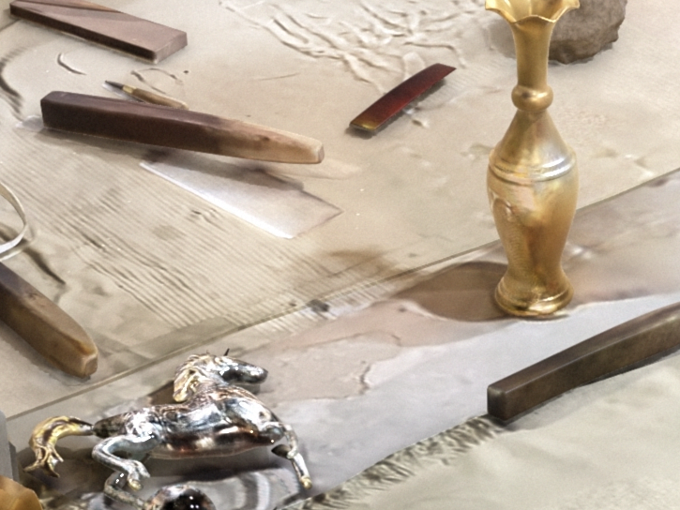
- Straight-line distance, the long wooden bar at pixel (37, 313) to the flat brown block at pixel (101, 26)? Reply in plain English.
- The estimated distance from the flat brown block at pixel (101, 26) to the long wooden bar at pixel (37, 313) is 0.59 metres.
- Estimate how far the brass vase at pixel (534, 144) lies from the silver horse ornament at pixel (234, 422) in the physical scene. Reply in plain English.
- The estimated distance from the brass vase at pixel (534, 144) to the silver horse ornament at pixel (234, 422) is 0.37 metres.
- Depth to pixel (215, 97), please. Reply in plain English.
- The range from the camera to pixel (215, 97) is 3.27 metres.
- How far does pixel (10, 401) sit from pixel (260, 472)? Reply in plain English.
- Between pixel (260, 472) and pixel (10, 401), the distance is 0.24 metres.
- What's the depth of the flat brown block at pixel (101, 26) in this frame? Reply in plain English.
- The image puts the flat brown block at pixel (101, 26) at a depth of 3.38 metres.
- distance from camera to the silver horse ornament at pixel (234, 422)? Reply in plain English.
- The distance from the camera to the silver horse ornament at pixel (234, 422) is 2.70 metres.
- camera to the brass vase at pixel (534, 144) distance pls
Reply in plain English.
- The z-distance from the camera to the brass vase at pixel (534, 144) is 2.83 metres.
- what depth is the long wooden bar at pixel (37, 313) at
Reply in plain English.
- Measured from the camera, the long wooden bar at pixel (37, 313) is 2.87 metres away.
